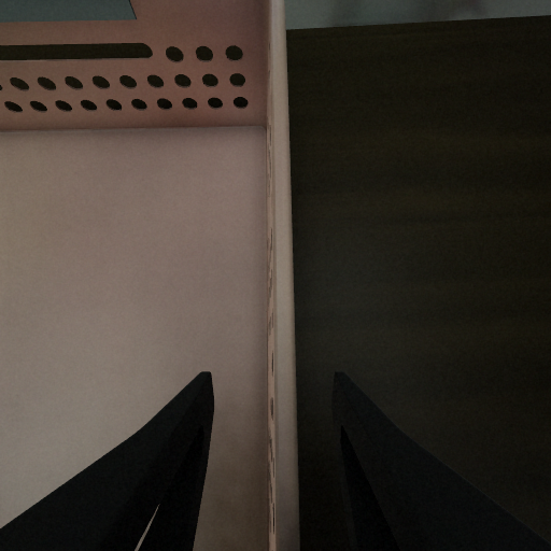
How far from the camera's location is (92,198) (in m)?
0.208

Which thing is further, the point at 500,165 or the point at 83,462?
the point at 500,165

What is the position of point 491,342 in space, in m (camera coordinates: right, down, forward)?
(0.114, 0.036, 0.184)

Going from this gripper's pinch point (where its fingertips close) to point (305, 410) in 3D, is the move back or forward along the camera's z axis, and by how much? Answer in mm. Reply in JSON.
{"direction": "forward", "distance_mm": 71}

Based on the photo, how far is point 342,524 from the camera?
16.3 centimetres

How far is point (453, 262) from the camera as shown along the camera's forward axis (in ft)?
0.646

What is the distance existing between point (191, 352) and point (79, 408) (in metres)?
0.062

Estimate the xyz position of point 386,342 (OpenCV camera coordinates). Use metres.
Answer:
(0.059, 0.036, 0.185)

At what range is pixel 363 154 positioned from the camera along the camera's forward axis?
217 millimetres

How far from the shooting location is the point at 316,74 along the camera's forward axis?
0.234 meters

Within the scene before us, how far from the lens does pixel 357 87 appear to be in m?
0.231

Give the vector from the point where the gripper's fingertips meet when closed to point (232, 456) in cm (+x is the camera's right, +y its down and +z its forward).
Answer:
(-2.0, 5.4, 6.3)

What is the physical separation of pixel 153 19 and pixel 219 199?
3.49 inches

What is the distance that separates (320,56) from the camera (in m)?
0.238

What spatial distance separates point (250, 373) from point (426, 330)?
0.318ft

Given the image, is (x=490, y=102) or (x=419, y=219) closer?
(x=419, y=219)

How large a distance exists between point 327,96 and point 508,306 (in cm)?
16.8

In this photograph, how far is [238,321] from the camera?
0.186 m

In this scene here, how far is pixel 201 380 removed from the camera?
0.094 m

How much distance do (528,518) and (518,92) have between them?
24.6 centimetres

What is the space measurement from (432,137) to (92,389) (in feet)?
0.804

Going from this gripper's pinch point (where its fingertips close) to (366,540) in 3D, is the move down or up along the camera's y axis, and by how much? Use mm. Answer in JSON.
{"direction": "down", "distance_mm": 25}

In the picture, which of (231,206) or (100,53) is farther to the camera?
(100,53)

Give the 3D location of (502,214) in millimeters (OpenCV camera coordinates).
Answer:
(133, -36, 204)

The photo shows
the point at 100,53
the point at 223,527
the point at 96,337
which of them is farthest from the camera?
the point at 100,53

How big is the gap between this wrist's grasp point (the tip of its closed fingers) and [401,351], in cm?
10.4

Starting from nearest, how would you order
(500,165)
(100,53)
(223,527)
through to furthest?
(223,527) → (500,165) → (100,53)
